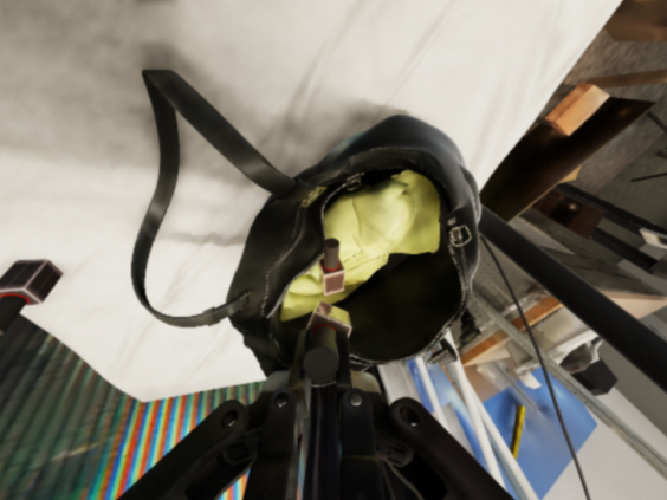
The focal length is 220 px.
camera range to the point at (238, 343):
47.9 cm.
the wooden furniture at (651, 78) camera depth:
101.6 cm.
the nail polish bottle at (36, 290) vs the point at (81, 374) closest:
The nail polish bottle at (36, 290).
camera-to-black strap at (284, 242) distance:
21.3 cm.
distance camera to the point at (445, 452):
6.8 cm.
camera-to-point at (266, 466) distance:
6.2 cm.
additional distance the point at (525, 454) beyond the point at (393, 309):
86.9 cm.
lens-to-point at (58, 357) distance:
81.3 cm.
